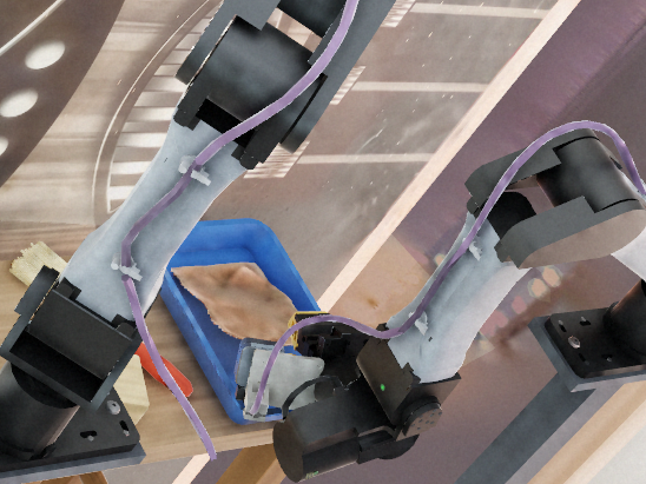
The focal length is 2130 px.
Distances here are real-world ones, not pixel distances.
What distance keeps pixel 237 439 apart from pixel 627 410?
183.5 cm

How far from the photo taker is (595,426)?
382.1 cm

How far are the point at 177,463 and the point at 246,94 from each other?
1.561 metres

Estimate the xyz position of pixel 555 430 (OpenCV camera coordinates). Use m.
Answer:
(0.231, 0.187, 2.112)

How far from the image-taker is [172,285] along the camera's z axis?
6.813 feet

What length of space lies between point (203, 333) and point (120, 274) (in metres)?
0.600

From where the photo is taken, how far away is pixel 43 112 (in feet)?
6.710

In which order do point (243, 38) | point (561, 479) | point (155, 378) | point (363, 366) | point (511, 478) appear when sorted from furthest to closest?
point (561, 479) > point (511, 478) > point (155, 378) > point (363, 366) > point (243, 38)

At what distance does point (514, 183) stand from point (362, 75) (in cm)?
57.1

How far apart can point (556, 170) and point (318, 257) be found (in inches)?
33.09

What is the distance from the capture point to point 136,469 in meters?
2.792

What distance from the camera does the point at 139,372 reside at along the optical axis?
6.468 feet

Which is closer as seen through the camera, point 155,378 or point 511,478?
point 155,378

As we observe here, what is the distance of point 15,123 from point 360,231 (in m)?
0.627

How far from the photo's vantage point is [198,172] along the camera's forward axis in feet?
4.513

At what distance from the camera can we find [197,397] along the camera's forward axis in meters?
2.038

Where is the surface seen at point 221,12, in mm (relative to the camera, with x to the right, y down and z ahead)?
(-63, -143, 1326)

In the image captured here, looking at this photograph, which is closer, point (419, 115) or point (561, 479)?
point (419, 115)

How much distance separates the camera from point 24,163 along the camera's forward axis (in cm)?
209.9

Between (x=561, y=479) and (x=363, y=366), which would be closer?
(x=363, y=366)

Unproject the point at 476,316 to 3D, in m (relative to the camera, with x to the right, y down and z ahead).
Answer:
(0.130, 0.063, 1.798)

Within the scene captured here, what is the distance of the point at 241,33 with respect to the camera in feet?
4.367

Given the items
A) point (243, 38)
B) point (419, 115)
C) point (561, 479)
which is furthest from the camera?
point (561, 479)
